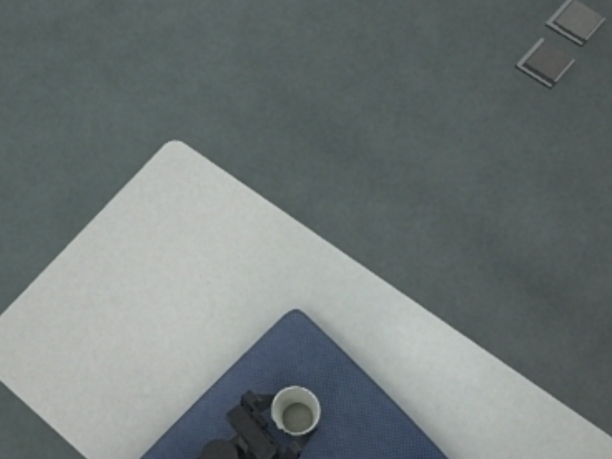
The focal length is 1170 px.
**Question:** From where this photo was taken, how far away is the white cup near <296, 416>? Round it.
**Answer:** 197 centimetres.

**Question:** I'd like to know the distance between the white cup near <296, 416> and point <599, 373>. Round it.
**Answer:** Straight line: 110 centimetres.

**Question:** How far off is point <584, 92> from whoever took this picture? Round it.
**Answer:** The depth is 308 centimetres.

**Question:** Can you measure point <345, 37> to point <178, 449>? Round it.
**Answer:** I'd say 150 centimetres.

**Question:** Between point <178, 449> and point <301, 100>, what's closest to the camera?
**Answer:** It looks like point <178, 449> is nearer.

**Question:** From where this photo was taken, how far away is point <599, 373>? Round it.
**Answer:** 282 centimetres, roughly.

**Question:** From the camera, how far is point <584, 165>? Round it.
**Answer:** 301 centimetres.

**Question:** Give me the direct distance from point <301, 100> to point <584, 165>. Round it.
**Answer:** Straight line: 73 centimetres.

